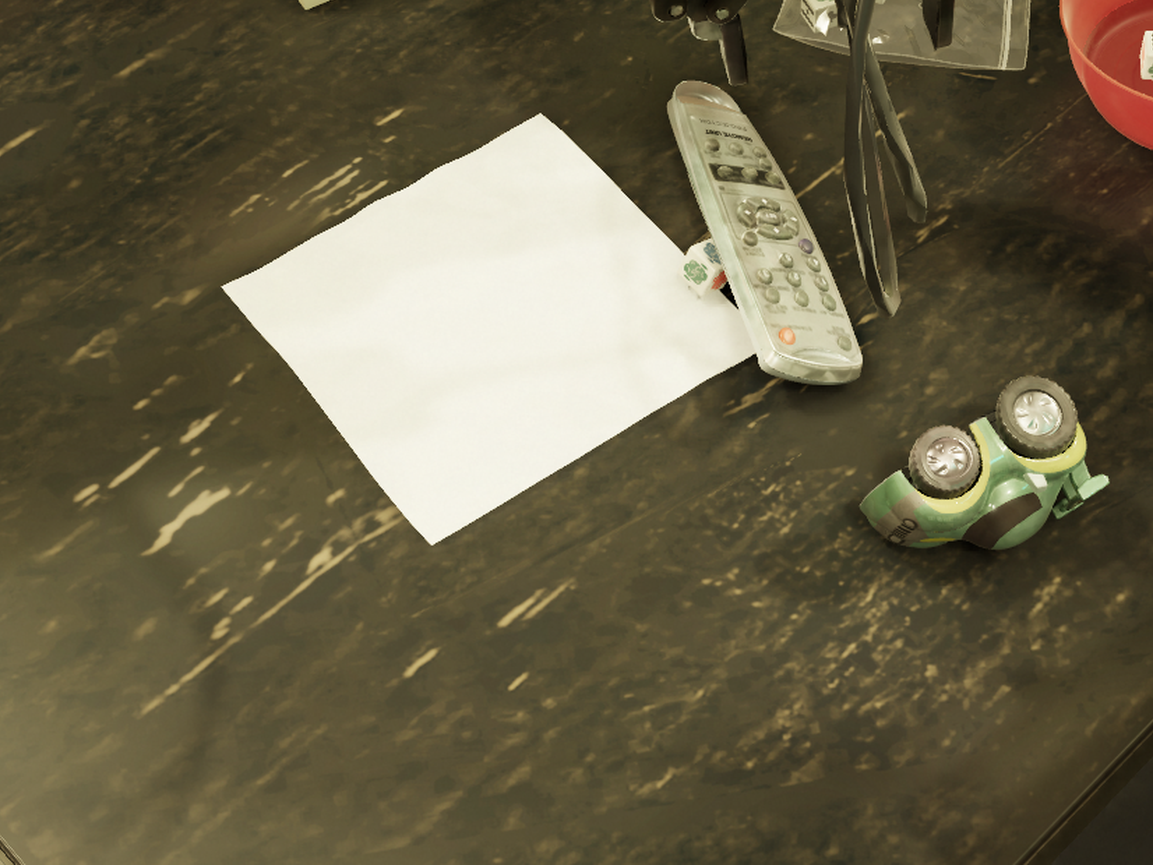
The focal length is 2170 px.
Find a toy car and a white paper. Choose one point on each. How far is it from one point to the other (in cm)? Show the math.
Toy car: at (995, 480), depth ≈ 79.5 cm
White paper: at (492, 352), depth ≈ 89.6 cm
Difference across the image ≈ 19.6 cm
Depth difference = 89.6 − 79.5 = 10.1 cm
Total distance = √(difference across the image² + depth difference²) = √(19.6² + 10.1²) = 22.0 cm
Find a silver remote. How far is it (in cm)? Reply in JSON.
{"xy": [787, 268], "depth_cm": 88.9}
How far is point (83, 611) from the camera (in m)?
0.83
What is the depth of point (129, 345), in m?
0.91
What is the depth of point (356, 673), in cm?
80.8
